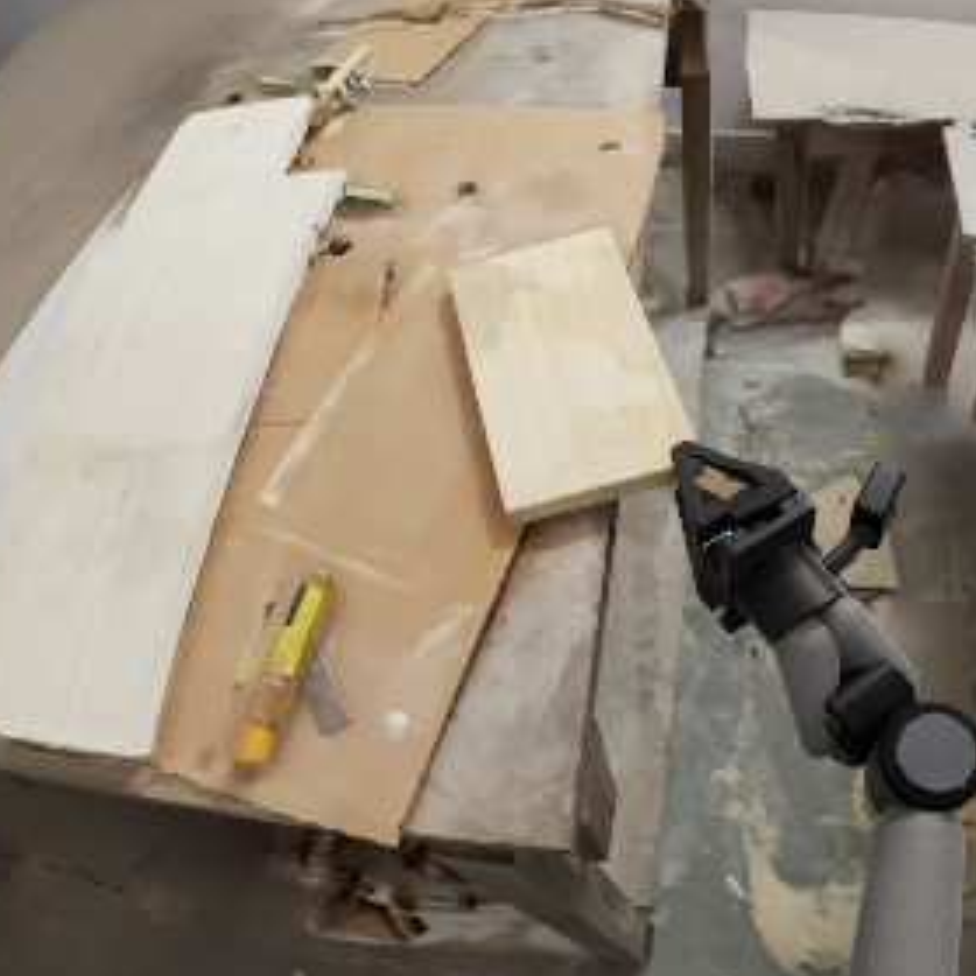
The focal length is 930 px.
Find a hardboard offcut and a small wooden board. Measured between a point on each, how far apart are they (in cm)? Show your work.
Hardboard offcut: pixel (407, 50), depth ≈ 96.6 cm
Small wooden board: pixel (557, 393), depth ≈ 64.7 cm
Gap in the image plane ≈ 51.5 cm
Depth gap = 96.6 - 64.7 = 31.9 cm
Total distance = sqrt(gap in the image plane^2 + depth gap^2) = sqrt(51.5^2 + 31.9^2) = 60.6 cm
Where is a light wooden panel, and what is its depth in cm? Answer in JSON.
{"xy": [15, 522], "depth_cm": 65.7}
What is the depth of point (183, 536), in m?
0.629
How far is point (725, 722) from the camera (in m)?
1.300
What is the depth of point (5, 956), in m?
1.187
